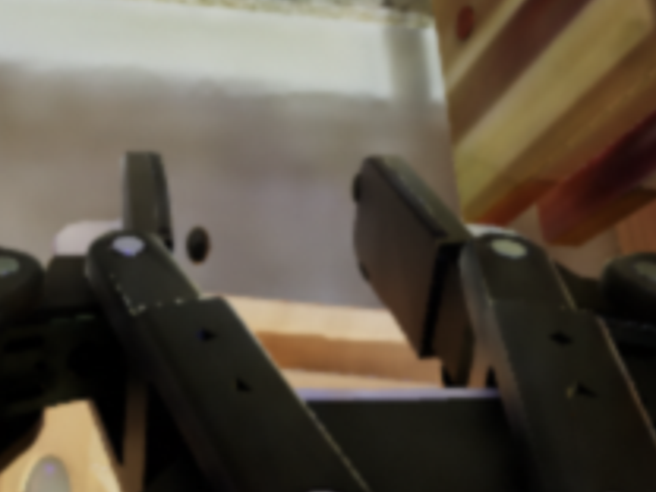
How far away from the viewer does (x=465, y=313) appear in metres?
0.14

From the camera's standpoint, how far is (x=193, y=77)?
28.75 inches

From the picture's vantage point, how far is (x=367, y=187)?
172mm

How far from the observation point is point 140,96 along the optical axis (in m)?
0.71

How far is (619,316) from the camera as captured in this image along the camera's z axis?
13.5cm

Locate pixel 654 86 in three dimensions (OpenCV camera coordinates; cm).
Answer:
(16.1, -8.5, 49.9)

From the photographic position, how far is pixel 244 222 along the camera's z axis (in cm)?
69.5

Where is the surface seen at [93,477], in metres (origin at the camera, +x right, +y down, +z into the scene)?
(-0.076, 0.074, 0.284)

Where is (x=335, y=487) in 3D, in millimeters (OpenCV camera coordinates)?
(0, 20, 81)

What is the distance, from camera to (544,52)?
582 millimetres

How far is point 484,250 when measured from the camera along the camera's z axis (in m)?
0.14

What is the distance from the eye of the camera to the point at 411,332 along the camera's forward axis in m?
0.15
